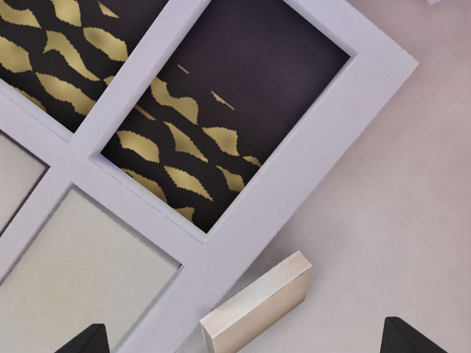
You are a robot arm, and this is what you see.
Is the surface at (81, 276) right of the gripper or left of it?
Left.
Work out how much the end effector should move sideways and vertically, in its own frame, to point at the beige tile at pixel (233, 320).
Left by 4mm, down by 47mm.
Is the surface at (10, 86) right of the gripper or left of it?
Left.
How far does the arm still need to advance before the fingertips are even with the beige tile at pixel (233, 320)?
Approx. 59mm.
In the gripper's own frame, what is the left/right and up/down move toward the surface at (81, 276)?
Left by 65mm, down by 32mm.
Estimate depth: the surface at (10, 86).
Approx. 183mm.
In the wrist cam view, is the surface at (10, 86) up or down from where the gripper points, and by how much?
Up by 38mm.
